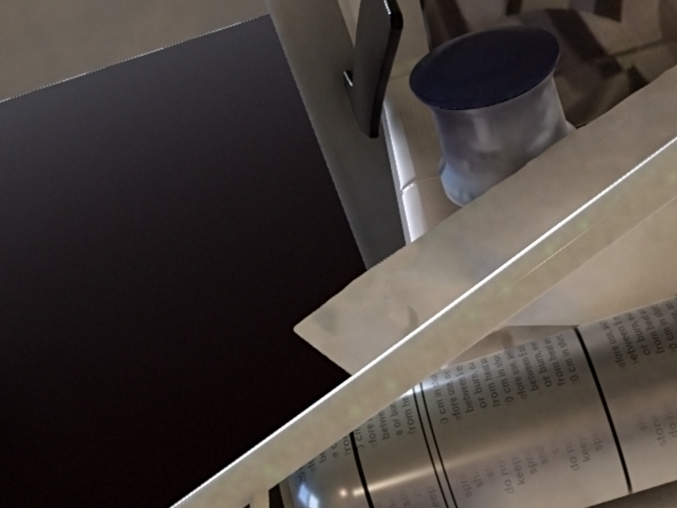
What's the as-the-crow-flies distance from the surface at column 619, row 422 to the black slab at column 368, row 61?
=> It's about 23.9 centimeters.
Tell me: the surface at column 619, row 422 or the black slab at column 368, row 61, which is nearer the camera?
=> I'd say the surface at column 619, row 422.
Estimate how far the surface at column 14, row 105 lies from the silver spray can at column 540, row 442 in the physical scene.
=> The distance is about 123.7 centimeters.
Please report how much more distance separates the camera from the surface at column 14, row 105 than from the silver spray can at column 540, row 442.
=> Roughly 113.7 centimeters farther from the camera.
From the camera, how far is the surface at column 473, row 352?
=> The camera is 48.5 centimeters from the surface at column 473, row 352.
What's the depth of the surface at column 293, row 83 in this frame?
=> It's 131.7 centimeters away.
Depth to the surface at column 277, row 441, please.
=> Roughly 22.5 centimeters.
